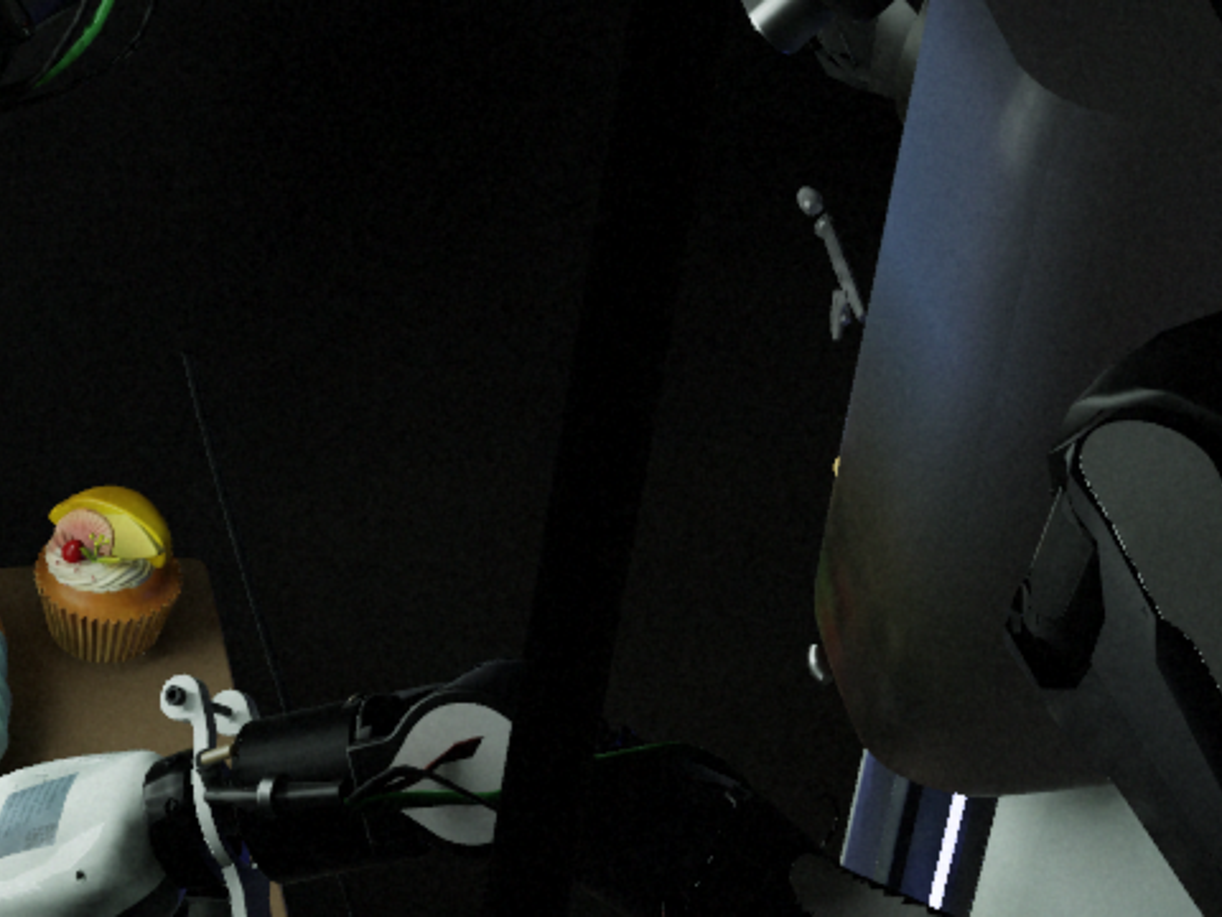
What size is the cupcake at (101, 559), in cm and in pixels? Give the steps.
Physical size ≈ 8.1 cm
Opposite edges: (81, 492), (133, 659)
Size in pixels = √((133 − 81)² + (659 − 492)²) = 175 px
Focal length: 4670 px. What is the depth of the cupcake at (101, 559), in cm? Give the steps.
Depth = focal length × physical size / size in pixels = 4670 × 8.1 / 175 = 216.2 cm
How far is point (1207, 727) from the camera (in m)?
1.60
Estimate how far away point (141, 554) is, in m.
2.09
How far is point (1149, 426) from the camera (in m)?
1.68
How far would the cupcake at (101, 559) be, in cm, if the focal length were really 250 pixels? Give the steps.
Depth = focal length × physical size / size in pixels = 250 × 8.1 / 175 = 11.6 cm
